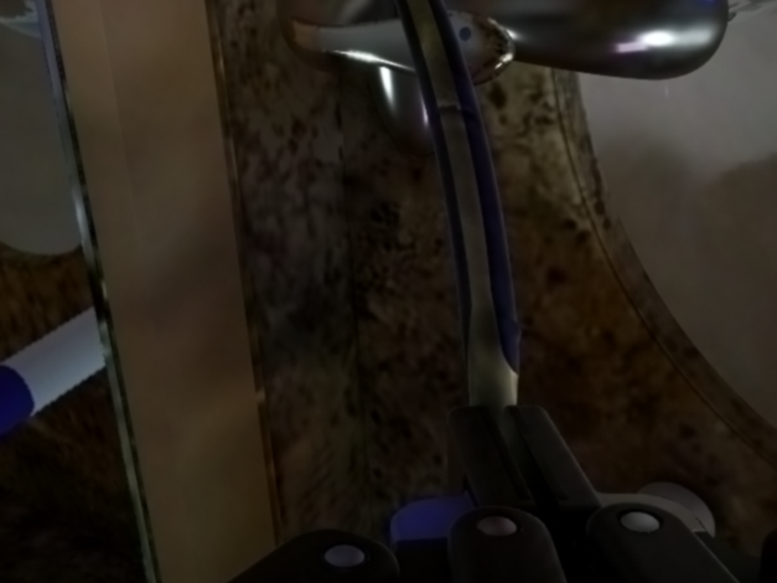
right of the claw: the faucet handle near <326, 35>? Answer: nope
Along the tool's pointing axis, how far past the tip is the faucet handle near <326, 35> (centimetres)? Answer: ~17.7 cm
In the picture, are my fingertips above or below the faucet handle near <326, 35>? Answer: below
